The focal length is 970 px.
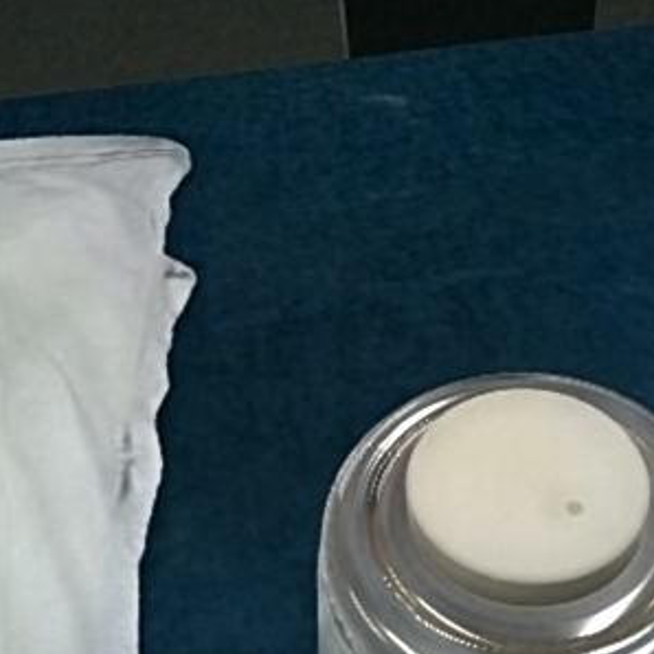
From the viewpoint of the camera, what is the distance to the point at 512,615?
0.377 feet

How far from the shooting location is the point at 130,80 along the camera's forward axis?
6.231ft

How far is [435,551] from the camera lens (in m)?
0.117

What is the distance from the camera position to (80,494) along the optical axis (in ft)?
0.867

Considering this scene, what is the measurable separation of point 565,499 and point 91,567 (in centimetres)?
16.1

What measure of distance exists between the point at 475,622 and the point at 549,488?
0.019 meters

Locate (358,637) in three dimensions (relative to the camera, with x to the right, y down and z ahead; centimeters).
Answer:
(0.4, 3.8, 12.0)

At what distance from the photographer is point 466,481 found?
0.400 ft

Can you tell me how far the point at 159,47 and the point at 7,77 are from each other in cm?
29.8

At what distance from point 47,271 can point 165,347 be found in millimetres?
61

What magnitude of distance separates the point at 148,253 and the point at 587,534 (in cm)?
24.5

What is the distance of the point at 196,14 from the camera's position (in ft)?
6.812

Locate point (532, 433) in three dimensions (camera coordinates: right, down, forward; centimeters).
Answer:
(2.7, 1.4, 12.6)

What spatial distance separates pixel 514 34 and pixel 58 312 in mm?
336

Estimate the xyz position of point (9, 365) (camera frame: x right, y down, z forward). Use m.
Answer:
(-0.096, 0.012, 0.303)

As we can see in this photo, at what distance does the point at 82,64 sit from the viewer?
1963 millimetres

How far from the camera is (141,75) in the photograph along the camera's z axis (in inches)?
75.10

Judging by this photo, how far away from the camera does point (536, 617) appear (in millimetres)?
114
